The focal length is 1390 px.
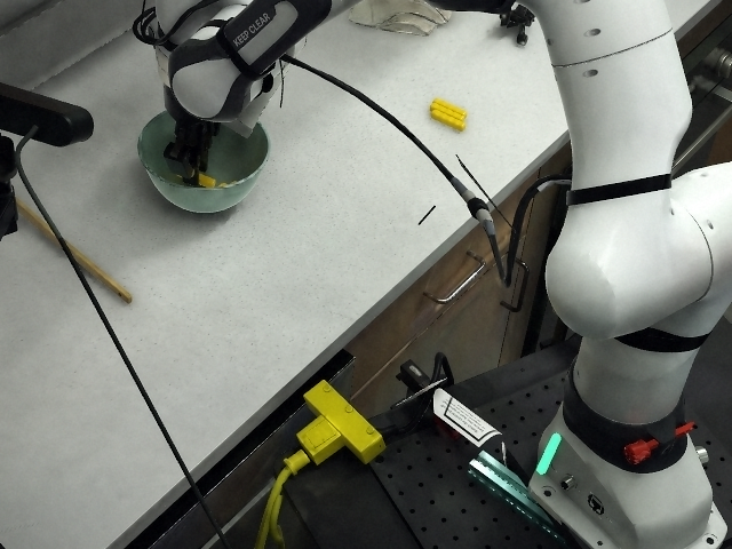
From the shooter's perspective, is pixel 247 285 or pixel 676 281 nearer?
pixel 676 281

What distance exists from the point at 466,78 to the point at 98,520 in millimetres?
886

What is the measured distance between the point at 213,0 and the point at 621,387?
613 millimetres

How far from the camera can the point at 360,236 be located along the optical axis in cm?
178.1

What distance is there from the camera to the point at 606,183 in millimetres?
1218

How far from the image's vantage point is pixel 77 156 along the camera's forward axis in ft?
6.066

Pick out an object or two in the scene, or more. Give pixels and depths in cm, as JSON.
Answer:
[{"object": "wooden spoon", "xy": [95, 271], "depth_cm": 168.5}]

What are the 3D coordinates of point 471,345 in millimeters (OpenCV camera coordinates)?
(164, 111, 2161)

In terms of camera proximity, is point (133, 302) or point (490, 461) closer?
point (490, 461)

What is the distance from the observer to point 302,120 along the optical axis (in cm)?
192.9

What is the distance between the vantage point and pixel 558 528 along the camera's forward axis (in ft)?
4.843

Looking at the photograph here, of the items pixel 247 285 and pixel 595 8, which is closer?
pixel 595 8

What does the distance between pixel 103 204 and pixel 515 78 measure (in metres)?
0.634

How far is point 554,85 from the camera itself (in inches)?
79.59

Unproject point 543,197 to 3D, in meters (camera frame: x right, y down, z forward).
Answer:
(0.267, -0.116, 2.087)

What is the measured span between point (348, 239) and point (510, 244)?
46.0cm

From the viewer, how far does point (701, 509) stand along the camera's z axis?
56.10 inches

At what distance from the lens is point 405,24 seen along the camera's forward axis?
2095mm
